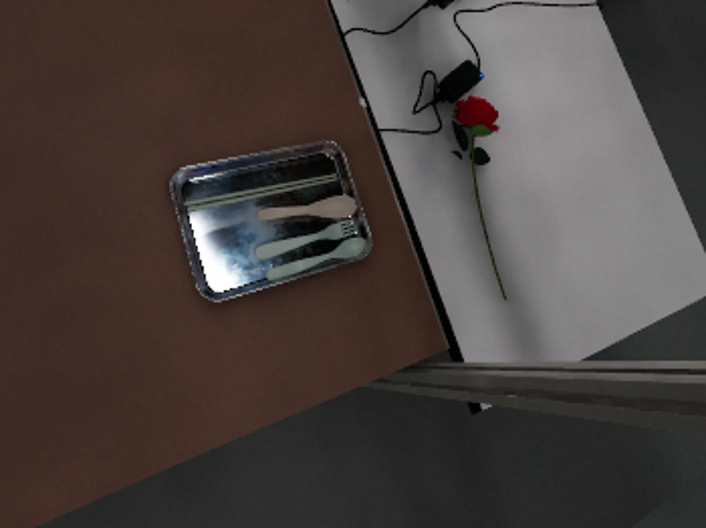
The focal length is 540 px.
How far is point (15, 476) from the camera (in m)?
0.618
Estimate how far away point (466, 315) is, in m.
0.882
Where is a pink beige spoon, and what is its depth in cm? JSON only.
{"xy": [347, 208], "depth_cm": 84.0}
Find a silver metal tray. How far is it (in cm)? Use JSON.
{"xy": [210, 246], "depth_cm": 76.0}
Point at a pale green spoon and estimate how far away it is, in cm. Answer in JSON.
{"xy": [281, 271], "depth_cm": 78.4}
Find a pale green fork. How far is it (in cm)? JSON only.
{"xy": [271, 250], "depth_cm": 78.6}
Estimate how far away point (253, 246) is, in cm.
78.1
